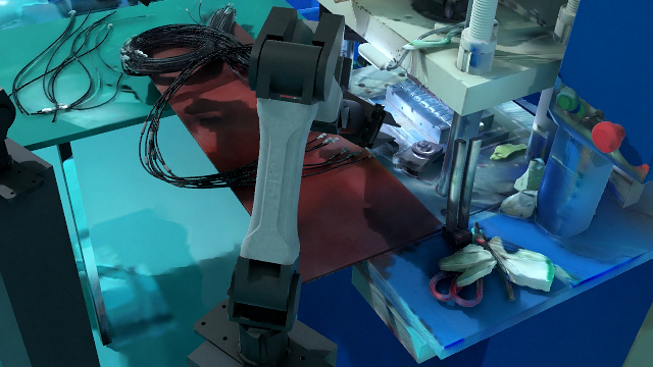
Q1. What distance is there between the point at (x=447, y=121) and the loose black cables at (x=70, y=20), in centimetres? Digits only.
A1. 99

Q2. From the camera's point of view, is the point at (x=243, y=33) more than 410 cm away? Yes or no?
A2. no

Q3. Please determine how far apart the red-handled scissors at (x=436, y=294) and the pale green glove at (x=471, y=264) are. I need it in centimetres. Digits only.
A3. 7

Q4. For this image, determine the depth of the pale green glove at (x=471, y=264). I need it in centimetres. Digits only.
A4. 106

